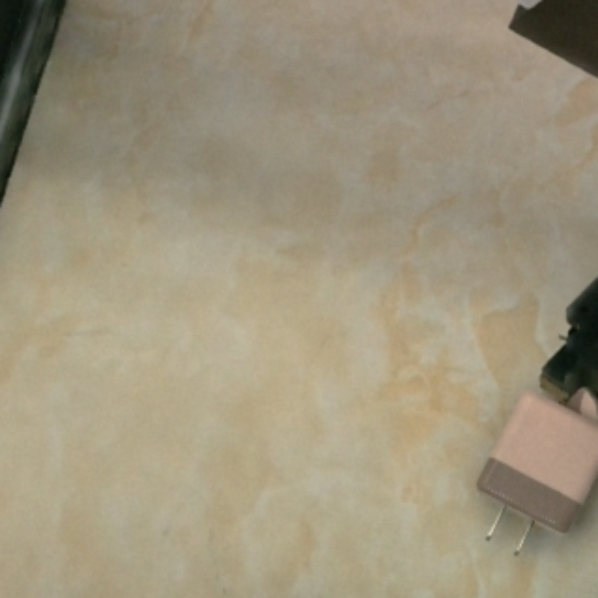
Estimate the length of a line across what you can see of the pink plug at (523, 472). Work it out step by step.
Physical size ≈ 4.1 cm
Endpoints: (489, 456), (582, 502)
Size in the image = √((582 - 489)² + (502 - 456)²) = 104 px
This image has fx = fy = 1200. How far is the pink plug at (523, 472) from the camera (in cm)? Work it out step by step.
Distance from the camera = focal length · physical size / size in the image = 1200 · 4.1 / 104 = 47.3 cm
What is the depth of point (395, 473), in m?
0.512
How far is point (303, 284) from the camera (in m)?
0.535
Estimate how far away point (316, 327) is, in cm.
53.0
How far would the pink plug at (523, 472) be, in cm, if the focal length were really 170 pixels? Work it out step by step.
Distance from the camera = focal length · physical size / size in the image = 170 · 4.1 / 104 = 6.7 cm
